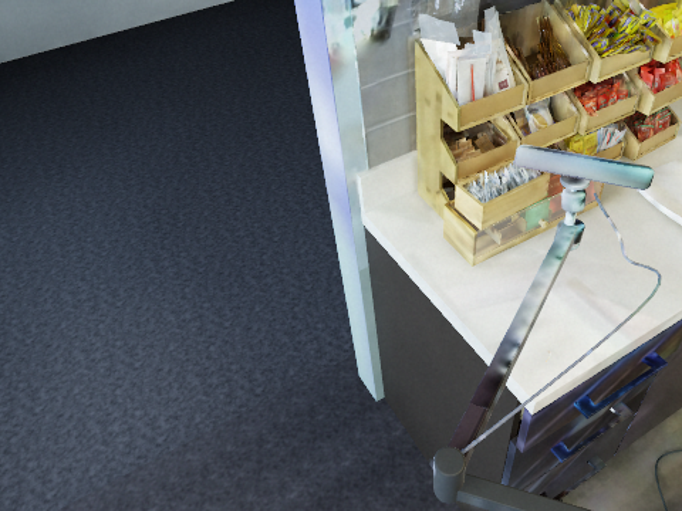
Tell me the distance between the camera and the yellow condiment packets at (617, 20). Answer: 113.4 centimeters
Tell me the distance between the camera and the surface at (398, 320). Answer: 141.8 centimeters
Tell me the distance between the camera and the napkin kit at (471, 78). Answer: 100.1 centimeters
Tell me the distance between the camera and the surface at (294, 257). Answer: 248.3 centimeters
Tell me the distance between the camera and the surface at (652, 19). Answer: 110.4 centimeters
